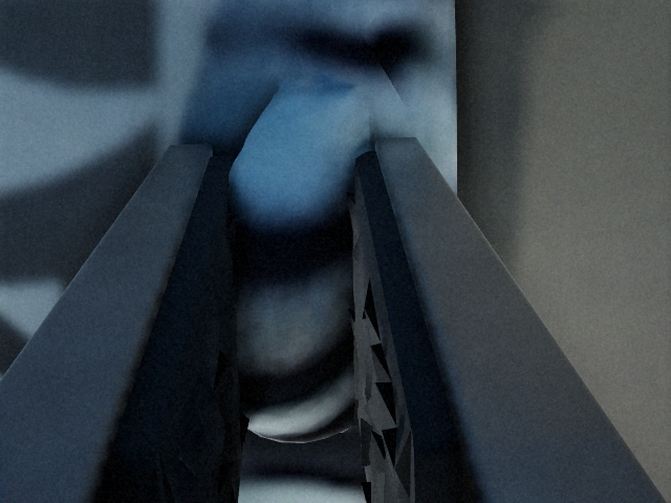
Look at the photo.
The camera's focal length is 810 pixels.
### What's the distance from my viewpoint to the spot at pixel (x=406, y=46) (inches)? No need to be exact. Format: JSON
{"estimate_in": 3}

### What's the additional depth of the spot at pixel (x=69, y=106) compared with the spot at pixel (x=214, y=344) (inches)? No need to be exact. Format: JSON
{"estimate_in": 1}

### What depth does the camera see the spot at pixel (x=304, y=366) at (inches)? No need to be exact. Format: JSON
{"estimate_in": 3}

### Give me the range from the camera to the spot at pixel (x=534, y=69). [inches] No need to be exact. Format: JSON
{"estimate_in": 3}

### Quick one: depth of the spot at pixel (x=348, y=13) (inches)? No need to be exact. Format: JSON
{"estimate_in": 3}

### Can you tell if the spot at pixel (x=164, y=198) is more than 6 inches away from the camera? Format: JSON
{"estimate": false}

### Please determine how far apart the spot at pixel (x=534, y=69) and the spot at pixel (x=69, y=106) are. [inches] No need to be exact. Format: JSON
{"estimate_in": 2}

